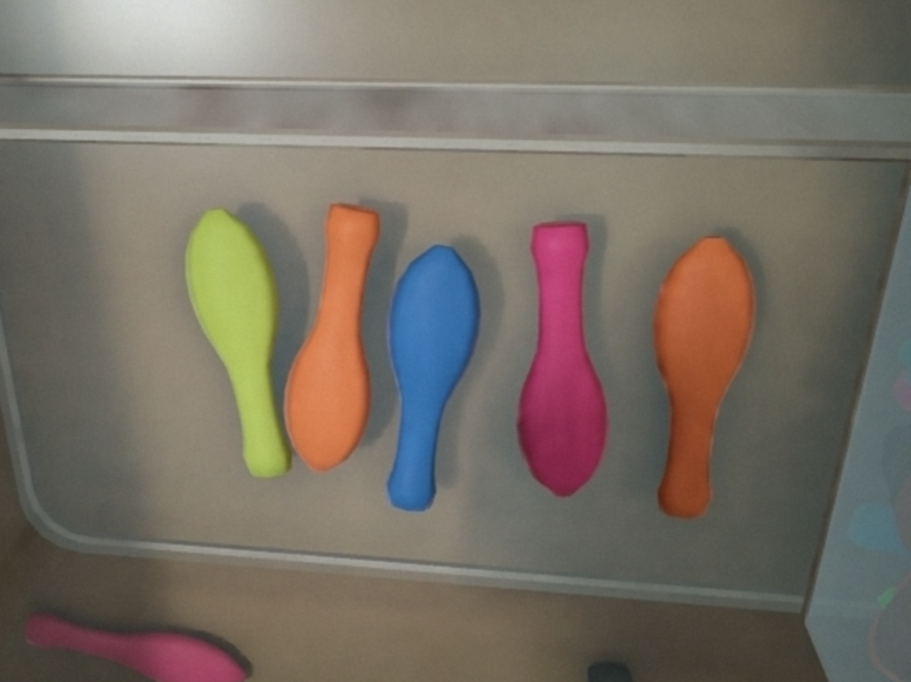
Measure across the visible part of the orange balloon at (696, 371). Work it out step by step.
True span: about 4.8 cm
Edges: (676, 516), (716, 236)
Span in the image = sqrt((716 - 676)^2 + (516 - 236)^2) = 283 px
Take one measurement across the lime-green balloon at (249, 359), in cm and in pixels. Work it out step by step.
True span: about 4.8 cm
Edges: (212, 209), (279, 475)
Span in the image = sqrt((279 - 212)^2 + (475 - 209)^2) = 274 px
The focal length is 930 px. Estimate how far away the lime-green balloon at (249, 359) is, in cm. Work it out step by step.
Depth = focal length * true span / span in the image = 930 * 4.8 / 274 = 16.3 cm
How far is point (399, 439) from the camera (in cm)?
16.2
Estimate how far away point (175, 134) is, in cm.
9.9
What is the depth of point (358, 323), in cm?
15.3
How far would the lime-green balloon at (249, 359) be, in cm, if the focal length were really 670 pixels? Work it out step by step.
Depth = focal length * true span / span in the image = 670 * 4.8 / 274 = 11.7 cm
